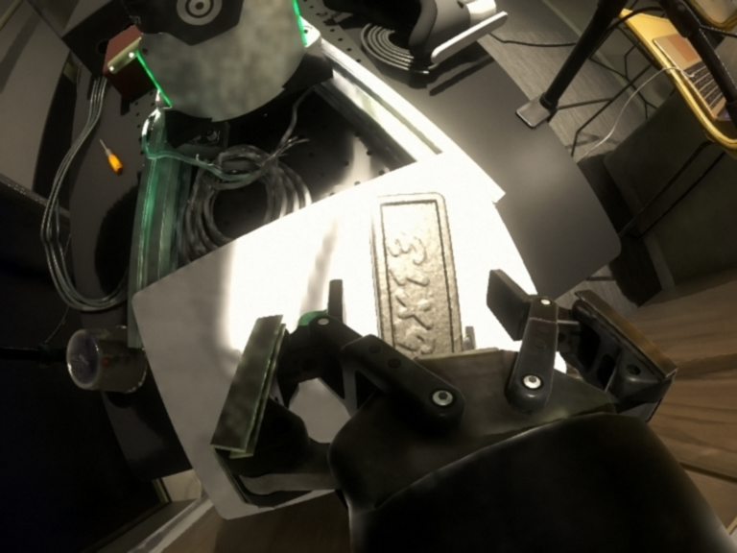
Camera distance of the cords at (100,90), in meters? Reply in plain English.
Seen from the camera, the cords at (100,90) lies at a depth of 0.341 m.
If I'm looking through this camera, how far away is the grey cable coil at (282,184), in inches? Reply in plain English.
From where the picture was taken, the grey cable coil at (282,184) is about 10.3 in away.
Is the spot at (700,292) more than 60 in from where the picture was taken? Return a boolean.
false
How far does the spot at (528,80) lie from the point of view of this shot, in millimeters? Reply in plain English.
Looking through the camera, the spot at (528,80) is about 1242 mm away.
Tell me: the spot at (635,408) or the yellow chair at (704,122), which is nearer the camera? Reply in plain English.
In the comparison between the spot at (635,408) and the yellow chair at (704,122), the closer to the camera is the spot at (635,408).
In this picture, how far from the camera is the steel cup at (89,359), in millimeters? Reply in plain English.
Along the camera's viewing axis, the steel cup at (89,359) is 214 mm out.
